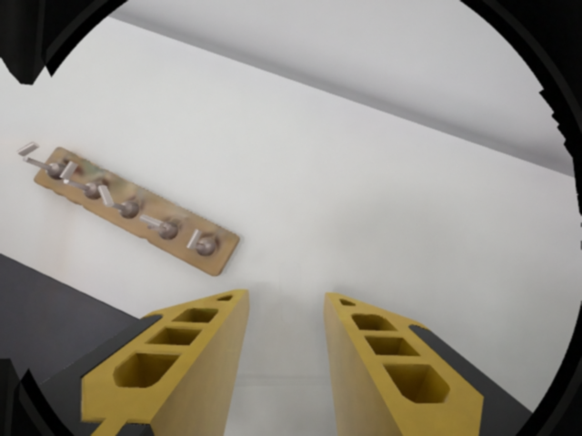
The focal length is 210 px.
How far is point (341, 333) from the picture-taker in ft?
0.22

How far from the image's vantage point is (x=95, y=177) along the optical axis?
11.4 cm

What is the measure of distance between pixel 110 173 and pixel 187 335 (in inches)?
4.13

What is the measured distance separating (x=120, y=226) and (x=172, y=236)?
29mm

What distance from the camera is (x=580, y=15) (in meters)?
0.01

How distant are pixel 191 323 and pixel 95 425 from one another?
3.0 centimetres

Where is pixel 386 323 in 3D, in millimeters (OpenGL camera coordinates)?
(31, -34, -68)

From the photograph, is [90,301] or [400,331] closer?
[400,331]

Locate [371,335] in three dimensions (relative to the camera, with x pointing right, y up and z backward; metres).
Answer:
(0.022, -0.033, -0.059)

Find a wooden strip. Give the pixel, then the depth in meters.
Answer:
(176, 226), 0.108 meters

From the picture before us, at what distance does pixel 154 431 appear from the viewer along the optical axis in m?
0.03

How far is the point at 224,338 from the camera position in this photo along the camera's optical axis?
0.07 m

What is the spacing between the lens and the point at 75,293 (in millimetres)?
106

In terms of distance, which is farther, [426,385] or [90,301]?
[90,301]

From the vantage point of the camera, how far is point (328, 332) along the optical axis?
8.5 centimetres

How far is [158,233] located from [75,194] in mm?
53

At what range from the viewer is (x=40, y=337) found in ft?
0.34

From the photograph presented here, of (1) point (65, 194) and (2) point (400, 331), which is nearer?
(2) point (400, 331)
